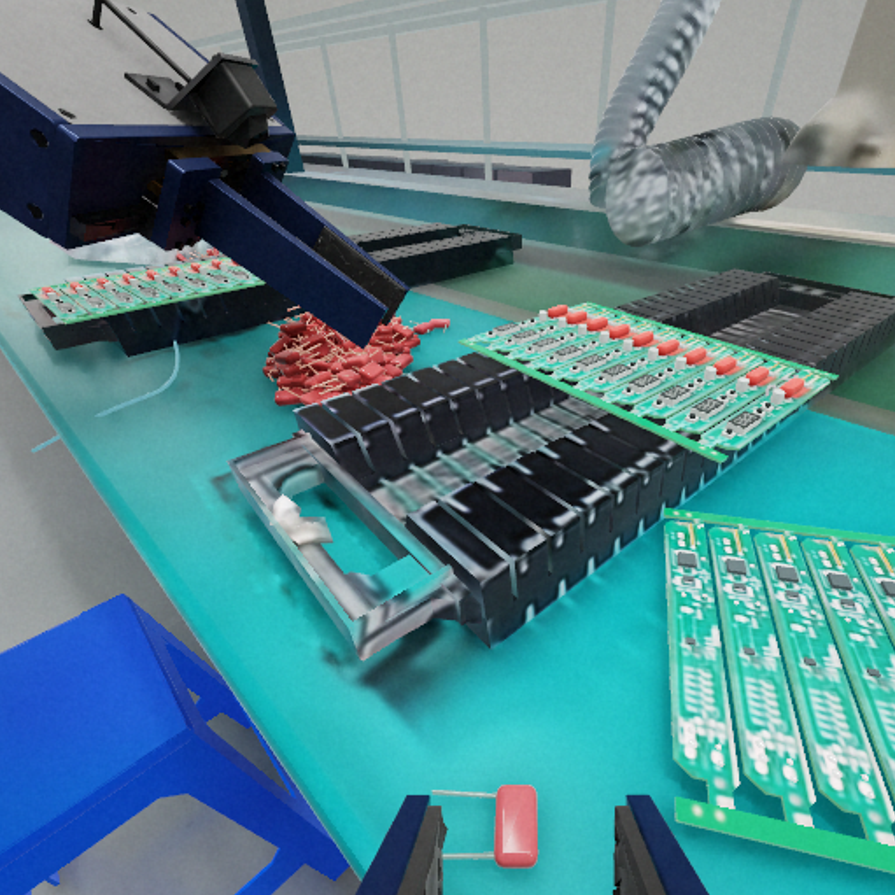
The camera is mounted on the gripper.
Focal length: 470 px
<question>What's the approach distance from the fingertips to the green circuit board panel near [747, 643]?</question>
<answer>7.2 centimetres</answer>
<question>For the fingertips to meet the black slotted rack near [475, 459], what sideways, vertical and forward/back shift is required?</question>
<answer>Left 2.2 centimetres, up 8.9 centimetres, forward 14.1 centimetres</answer>
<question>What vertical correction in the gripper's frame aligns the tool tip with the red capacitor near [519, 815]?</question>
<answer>Down 1.2 centimetres</answer>
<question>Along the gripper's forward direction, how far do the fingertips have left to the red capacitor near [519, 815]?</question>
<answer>4.1 centimetres</answer>
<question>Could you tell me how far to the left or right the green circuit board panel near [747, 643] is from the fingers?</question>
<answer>Right 6.9 centimetres</answer>
